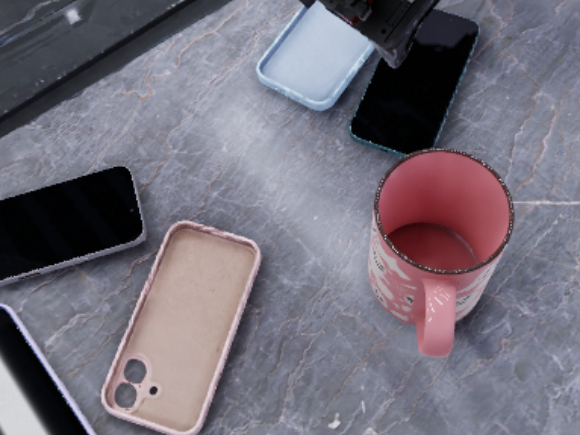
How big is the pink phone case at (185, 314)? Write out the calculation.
Physical size ≈ 15.4 cm
Opposite edges: (145, 427), (216, 229)
Size in pixels = √((216 - 145)² + (427 - 229)²) = 210 px
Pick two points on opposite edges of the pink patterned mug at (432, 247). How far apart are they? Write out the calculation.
Physical size ≈ 8.7 cm
Opposite edges: (372, 217), (490, 276)
Size in pixels = √((490 - 372)² + (276 - 217)²) = 132 px
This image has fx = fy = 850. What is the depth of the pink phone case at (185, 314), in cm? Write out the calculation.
Distance from the camera = focal length · physical size / size in pixels = 850 · 15.4 / 210 = 62.3 cm
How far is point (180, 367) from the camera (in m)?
0.610
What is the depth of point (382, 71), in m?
0.717
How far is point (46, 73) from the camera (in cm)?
74.4
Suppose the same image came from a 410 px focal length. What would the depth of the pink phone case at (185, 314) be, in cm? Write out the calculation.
Distance from the camera = focal length · physical size / size in pixels = 410 · 15.4 / 210 = 30.1 cm
